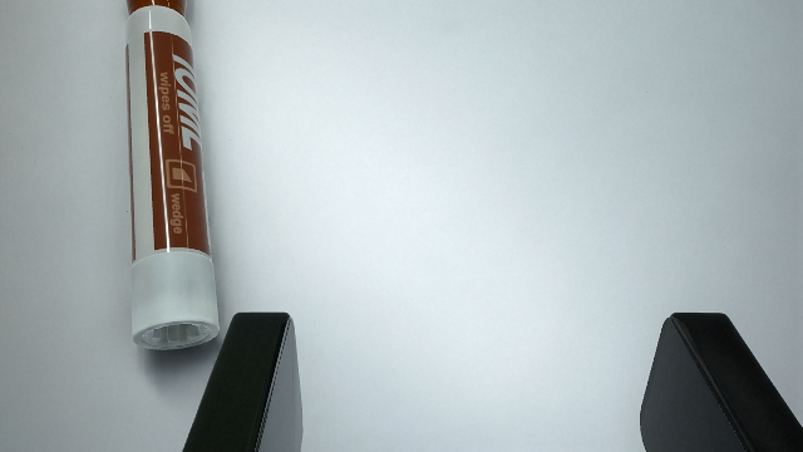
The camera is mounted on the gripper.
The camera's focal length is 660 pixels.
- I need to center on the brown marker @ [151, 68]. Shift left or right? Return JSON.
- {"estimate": "left"}
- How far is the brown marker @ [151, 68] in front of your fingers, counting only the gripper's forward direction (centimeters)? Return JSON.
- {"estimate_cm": 9.7}
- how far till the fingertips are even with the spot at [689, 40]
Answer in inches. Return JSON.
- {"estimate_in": 5.1}
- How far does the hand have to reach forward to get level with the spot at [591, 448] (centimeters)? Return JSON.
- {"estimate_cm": 3.1}
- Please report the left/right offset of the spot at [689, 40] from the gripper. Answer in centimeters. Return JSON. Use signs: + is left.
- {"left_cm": -7.6}
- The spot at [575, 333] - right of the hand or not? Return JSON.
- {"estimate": true}
